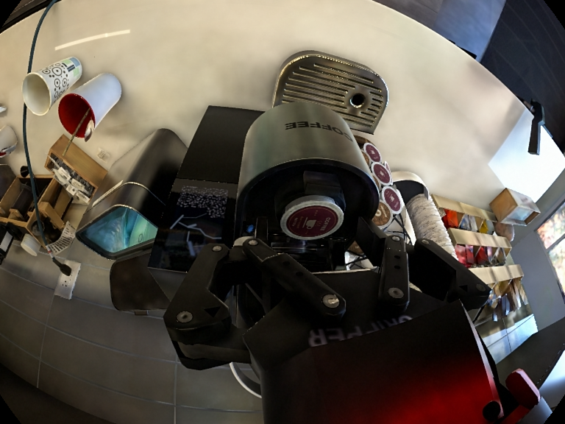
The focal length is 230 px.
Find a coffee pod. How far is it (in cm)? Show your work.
Position in the image: (299, 221)
Edge pixels: (281, 217), (343, 217)
Span in the image = 343 - 281 = 62 px
Physical span: about 4.9 cm
Depth = focal length * physical span / span in the image = 230 * 4.9 / 62 = 18.2 cm
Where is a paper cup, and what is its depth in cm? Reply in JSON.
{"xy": [51, 92], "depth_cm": 20.9}
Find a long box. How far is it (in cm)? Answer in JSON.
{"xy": [508, 206], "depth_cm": 57.7}
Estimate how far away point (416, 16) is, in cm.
78.0
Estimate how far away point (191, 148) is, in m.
0.303
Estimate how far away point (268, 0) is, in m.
0.252
